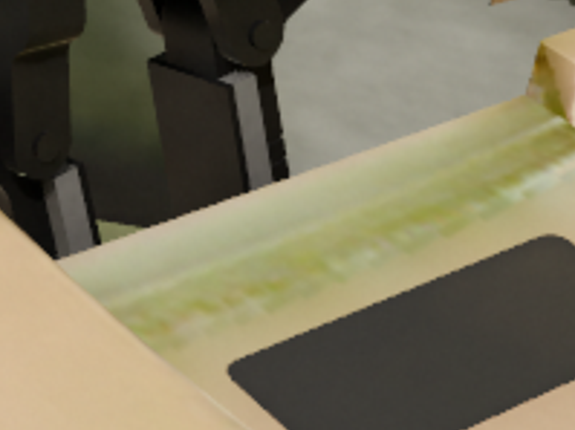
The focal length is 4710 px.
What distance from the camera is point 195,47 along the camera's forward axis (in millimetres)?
819

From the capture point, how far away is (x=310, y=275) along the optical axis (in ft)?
2.579

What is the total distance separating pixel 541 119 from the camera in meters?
0.839

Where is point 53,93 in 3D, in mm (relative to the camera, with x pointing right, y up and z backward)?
(-39, 20, -787)

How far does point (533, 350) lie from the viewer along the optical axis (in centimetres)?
77.9

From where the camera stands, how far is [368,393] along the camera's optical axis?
2.500 feet

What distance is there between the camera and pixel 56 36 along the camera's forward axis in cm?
77.9

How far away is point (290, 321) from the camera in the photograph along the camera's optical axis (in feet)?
2.541

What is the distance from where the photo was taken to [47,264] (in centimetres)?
73.2

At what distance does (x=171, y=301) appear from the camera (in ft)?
2.536
